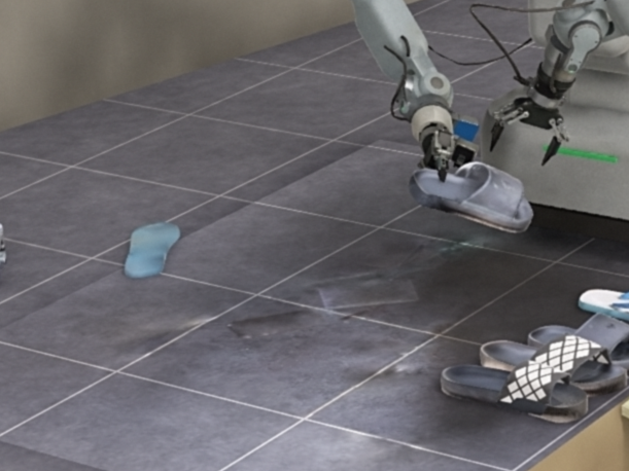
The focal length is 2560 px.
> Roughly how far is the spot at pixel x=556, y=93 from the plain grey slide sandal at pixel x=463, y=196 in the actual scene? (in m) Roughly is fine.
0.3 m
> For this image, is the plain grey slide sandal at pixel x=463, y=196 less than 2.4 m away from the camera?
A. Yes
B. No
B.
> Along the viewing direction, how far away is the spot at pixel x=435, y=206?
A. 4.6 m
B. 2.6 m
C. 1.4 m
A.
